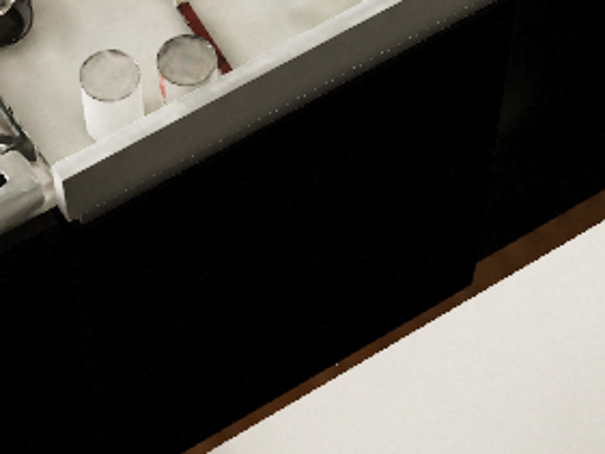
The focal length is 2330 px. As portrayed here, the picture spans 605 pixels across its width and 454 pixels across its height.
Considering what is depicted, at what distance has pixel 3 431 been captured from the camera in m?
3.268

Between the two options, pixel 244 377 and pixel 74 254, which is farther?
pixel 244 377

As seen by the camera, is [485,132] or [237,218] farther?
[485,132]

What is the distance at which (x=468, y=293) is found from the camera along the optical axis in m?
3.800

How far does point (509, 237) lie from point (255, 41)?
0.973 metres

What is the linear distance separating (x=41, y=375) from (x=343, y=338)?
635 mm

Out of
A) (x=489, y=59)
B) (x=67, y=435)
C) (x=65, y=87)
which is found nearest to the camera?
(x=65, y=87)

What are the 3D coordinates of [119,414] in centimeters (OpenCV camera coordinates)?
(-26.6, 27.2, 340.0)

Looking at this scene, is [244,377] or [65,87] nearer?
[65,87]

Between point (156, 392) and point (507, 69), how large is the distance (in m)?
0.696

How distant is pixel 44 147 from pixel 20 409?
508 millimetres

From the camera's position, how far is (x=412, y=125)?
3193mm

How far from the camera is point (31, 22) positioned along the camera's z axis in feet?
9.656

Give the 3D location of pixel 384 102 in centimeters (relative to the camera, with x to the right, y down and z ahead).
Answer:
(10.8, -16.5, 308.4)

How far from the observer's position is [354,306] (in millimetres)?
3591

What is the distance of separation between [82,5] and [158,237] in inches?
12.37

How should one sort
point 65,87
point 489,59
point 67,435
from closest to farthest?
point 65,87, point 489,59, point 67,435

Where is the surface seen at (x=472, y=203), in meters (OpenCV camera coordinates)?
(0.258, -0.036, 3.535)

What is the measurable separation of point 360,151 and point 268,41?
27.2 cm

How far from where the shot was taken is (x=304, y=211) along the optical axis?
3214 mm

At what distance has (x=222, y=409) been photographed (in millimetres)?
3617

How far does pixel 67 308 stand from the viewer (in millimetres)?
3079

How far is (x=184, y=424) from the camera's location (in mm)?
3575
